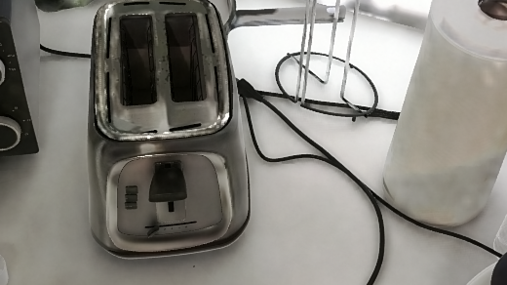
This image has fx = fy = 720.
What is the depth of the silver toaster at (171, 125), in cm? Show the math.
Actual span ~ 14.7 cm
Opposite edges: (87, 129), (241, 123)
Apparent span = sqrt((241 - 87)**2 + (129 - 123)**2) = 154 px
Depth = focal length * actual span / apparent span = 720 * 14.7 / 154 = 68.7 cm
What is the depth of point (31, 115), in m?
0.823
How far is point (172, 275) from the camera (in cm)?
78.0
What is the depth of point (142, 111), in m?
0.697
